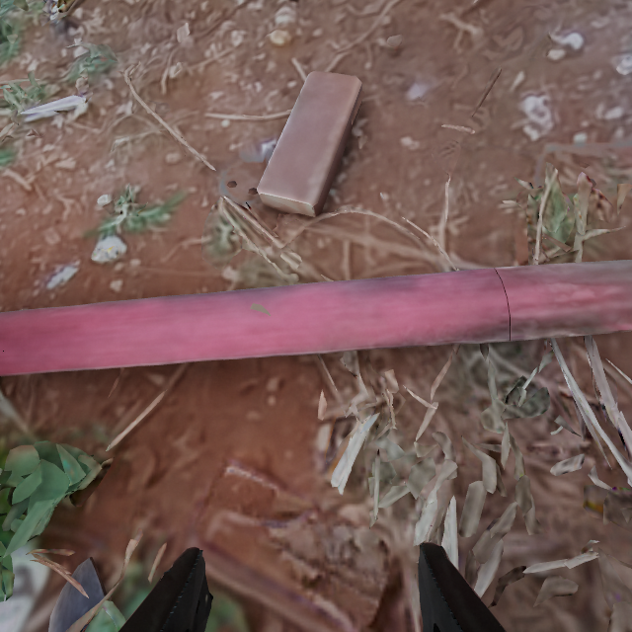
longest side of the brick at pixel (312, 154) (millimetres): 111
the long pinkish-red strip at pixel (376, 314) vs the brick at pixel (312, 154) farther: brick
real distance the weed at pixel (26, 470) to the brick at pixel (312, 154) (millimetres): 255
the weed at pixel (26, 470) distance to camera (millimetres): 193
the brick at pixel (312, 154) - width (millimetres): 47
